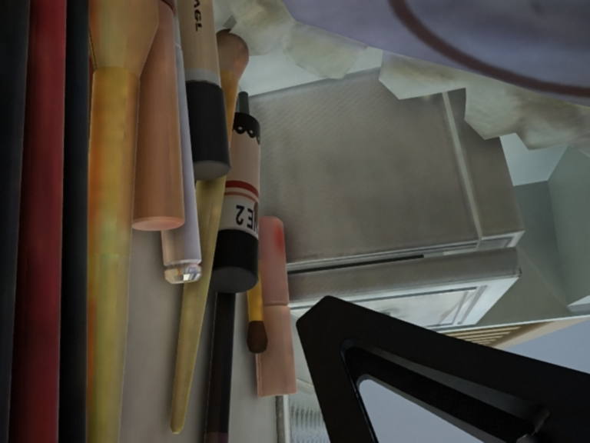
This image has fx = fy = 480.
Operator: Find the depth of the spot at x=582, y=71.
Robot: 7.1 in
Operator: Find the distance between the spot at x=84, y=356 and the camera.
Robot: 3.6 in
Operator: If I'm looking through this camera, how far away is the small makeup brush at x=260, y=344?
Robot: 7.9 in
Operator: So how much further back is the spot at x=155, y=94 than the spot at x=79, y=330, then?
Robot: 1.6 in
Operator: What depth would a depth sensor at the camera report for the spot at x=76, y=261?
Robot: 3.6 in
